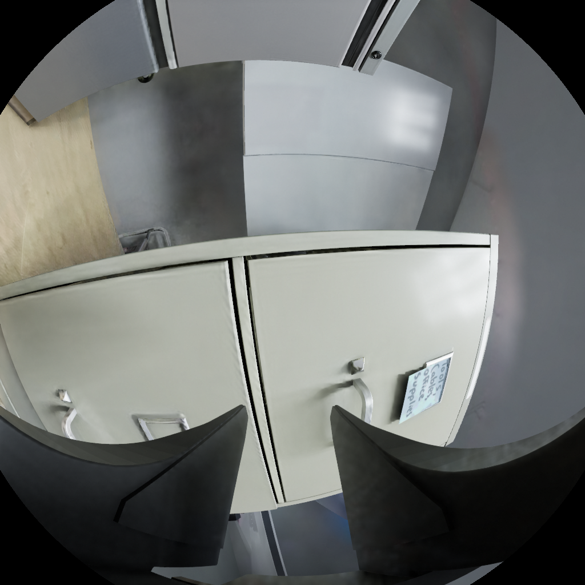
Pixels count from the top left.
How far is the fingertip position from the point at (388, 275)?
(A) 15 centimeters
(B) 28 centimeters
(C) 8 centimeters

A

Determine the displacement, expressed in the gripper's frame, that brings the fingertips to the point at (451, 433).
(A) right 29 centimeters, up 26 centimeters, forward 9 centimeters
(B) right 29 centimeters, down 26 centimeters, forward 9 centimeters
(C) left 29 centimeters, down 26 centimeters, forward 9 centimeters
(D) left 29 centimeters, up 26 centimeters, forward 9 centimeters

B

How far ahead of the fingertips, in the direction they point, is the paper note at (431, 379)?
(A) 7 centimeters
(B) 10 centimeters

B

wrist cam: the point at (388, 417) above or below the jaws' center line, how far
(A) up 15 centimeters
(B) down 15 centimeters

B

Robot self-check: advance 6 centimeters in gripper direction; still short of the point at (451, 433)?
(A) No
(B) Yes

B

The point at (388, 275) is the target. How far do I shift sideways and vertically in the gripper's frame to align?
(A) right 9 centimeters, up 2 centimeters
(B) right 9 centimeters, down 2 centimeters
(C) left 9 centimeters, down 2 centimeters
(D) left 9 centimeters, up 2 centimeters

A

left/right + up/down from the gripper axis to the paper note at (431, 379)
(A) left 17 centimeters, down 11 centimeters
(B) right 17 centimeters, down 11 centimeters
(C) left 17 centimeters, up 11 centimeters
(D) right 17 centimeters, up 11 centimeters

B

